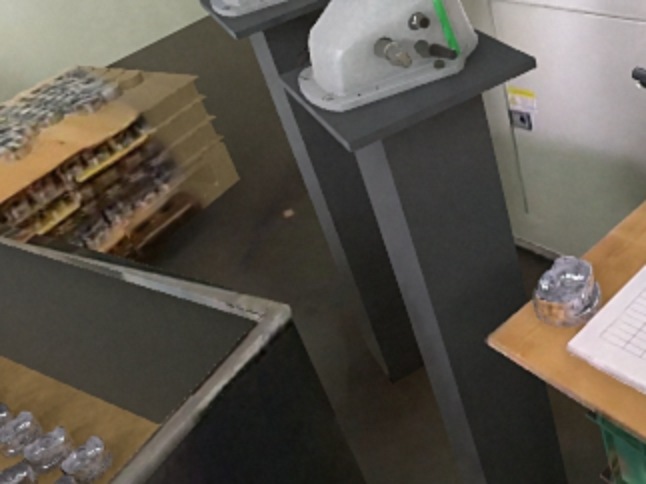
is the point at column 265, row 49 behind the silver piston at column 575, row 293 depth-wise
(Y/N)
Y

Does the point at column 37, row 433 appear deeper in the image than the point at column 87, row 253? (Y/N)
Y

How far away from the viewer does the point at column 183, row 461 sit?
It's 0.935 m away.

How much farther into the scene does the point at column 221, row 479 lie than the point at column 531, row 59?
That's about 0.144 m.

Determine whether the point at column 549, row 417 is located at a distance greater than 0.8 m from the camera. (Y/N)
Y

